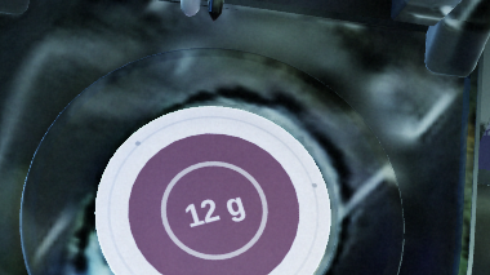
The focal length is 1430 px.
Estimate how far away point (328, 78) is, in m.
0.337
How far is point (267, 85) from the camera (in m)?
0.330
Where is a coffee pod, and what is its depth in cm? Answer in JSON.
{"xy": [228, 235], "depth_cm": 30.8}
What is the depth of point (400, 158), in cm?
33.3
